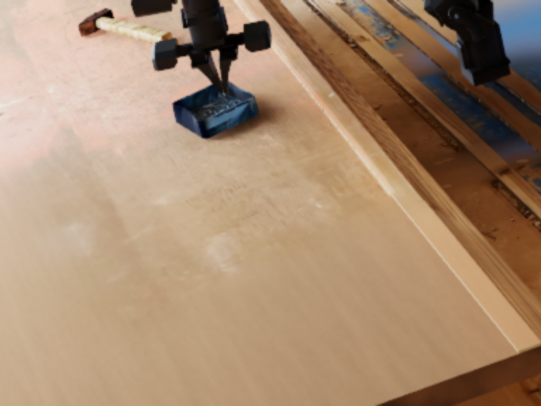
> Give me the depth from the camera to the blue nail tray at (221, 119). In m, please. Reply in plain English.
As far as I can tell, the blue nail tray at (221, 119) is 4.46 m from the camera.
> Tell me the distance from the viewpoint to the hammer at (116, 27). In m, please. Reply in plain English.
Along the camera's viewing axis, the hammer at (116, 27) is 4.89 m out.
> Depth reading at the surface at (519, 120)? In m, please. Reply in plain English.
The surface at (519, 120) is at a depth of 4.92 m.
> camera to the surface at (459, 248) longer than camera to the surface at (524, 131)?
Nope
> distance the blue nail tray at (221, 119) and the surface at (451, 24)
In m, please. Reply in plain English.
Measured point to point, the blue nail tray at (221, 119) and the surface at (451, 24) are 0.40 m apart.
